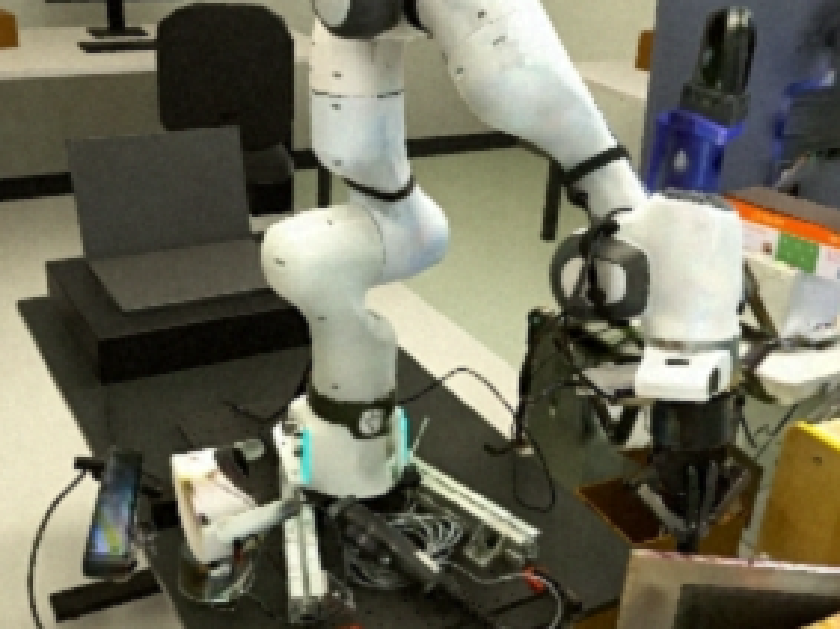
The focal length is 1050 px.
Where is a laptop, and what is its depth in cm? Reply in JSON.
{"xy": [194, 218], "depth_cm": 203.6}
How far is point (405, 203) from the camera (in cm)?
126.7
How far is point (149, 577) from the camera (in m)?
2.332
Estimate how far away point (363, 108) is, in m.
1.188
